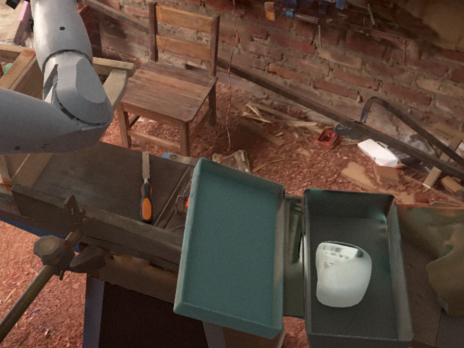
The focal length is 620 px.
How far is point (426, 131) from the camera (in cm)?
272.4
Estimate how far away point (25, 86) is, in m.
1.529
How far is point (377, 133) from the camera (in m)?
2.740
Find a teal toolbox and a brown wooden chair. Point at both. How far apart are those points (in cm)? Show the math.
Teal toolbox: pixel (249, 276), depth ~ 134.6 cm
Brown wooden chair: pixel (155, 93), depth ~ 274.0 cm
Offset in the image plane ~ 76.4 cm
Depth offset = 274.0 - 134.6 = 139.4 cm
Straight-line distance = sqrt(offset in the image plane**2 + depth offset**2) = sqrt(76.4**2 + 139.4**2) = 159.0 cm
